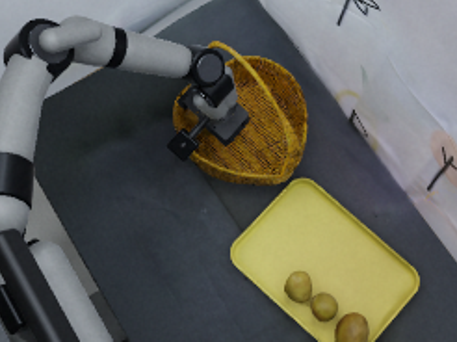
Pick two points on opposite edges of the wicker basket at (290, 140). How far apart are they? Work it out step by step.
Real size ≈ 24.6 cm
Opposite edges: (242, 183), (263, 57)
Size in the image = √((263 − 242)² + (183 − 57)²) = 128 px
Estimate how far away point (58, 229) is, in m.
2.731
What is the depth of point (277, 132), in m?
2.080
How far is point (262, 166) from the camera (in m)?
2.053
